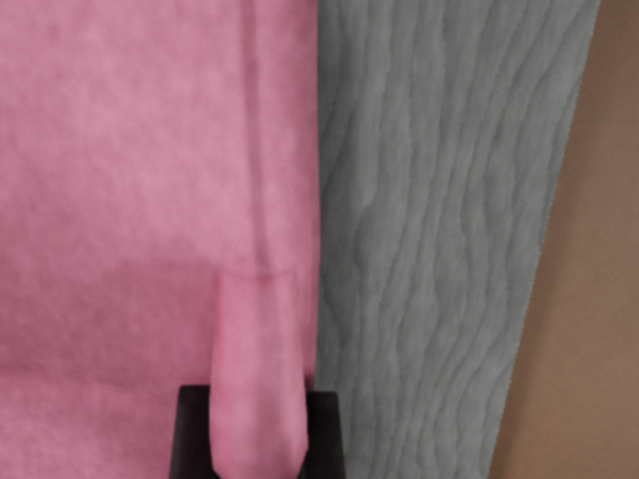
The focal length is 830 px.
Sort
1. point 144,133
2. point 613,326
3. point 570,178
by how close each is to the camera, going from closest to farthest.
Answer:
point 144,133 < point 570,178 < point 613,326

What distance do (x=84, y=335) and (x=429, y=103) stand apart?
0.062 m

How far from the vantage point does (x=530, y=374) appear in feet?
1.015

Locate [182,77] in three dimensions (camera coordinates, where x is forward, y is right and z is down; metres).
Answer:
(0.096, -0.016, -0.019)

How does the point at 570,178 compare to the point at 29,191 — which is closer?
the point at 29,191

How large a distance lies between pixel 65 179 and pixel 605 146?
0.614 ft

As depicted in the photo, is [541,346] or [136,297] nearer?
[136,297]

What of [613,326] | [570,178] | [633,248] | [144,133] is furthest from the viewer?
[613,326]

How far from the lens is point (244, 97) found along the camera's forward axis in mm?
98

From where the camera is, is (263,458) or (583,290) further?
(583,290)

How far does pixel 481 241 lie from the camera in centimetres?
14.5

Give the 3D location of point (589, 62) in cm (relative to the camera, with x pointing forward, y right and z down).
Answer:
(23.1, 7.3, -4.8)

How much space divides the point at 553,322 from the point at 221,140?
0.219 meters

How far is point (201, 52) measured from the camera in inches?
3.74

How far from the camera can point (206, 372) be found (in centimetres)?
11.8

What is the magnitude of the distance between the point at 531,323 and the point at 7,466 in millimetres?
196

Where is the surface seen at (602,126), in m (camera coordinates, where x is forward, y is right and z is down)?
(0.245, 0.081, -0.033)

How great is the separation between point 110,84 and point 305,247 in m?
0.031

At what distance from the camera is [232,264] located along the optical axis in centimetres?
10.5

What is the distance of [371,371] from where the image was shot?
0.530ft

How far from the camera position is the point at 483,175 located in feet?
0.448

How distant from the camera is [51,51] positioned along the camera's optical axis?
95 mm

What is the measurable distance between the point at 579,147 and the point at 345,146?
0.461ft
